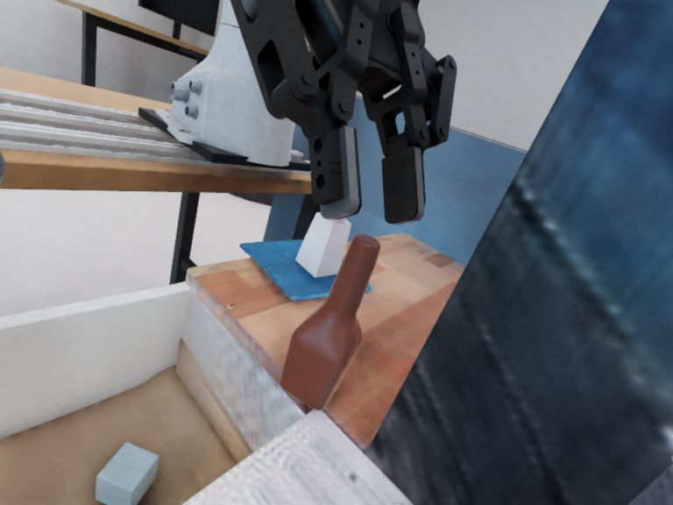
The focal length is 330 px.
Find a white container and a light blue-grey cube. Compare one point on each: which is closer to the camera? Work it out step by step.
White container: pixel (327, 237), depth ~ 31.3 cm
Light blue-grey cube: pixel (129, 467), depth ~ 20.5 cm
Depths: 20.5 < 31.3
Answer: light blue-grey cube
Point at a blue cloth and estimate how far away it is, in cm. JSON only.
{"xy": [292, 273], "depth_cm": 31.6}
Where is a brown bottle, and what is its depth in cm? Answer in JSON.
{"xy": [306, 365], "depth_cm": 18.4}
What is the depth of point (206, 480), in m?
0.237
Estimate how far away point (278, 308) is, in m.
0.269
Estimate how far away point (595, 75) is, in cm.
10.2
